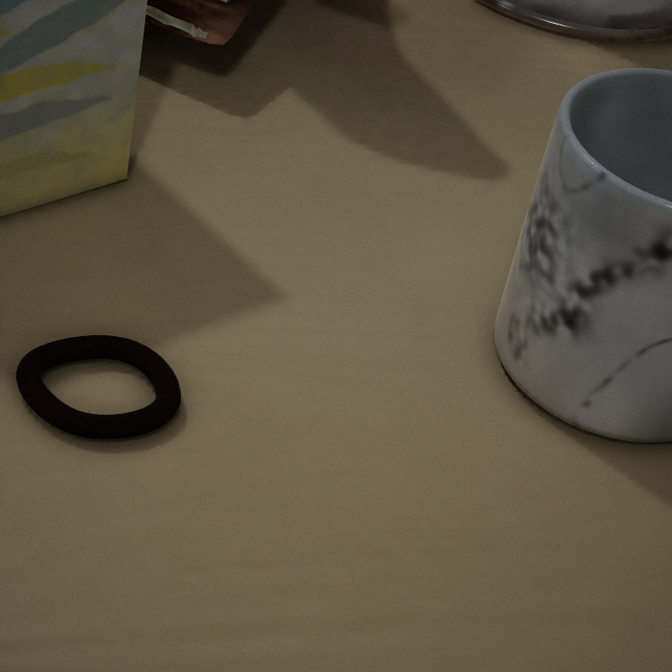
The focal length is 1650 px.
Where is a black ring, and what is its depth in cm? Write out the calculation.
Position in the image: (71, 421)
Opposite edges: (18, 387), (179, 387)
Apparent span = 179 - 18 = 161 px
Real span: about 5.4 cm
Depth = focal length * real span / apparent span = 1650 * 5.4 / 161 = 55.3 cm
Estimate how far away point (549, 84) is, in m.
0.79
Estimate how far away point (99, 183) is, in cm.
65.8
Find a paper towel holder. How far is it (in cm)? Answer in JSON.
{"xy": [500, 7], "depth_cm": 82.9}
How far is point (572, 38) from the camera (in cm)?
82.6
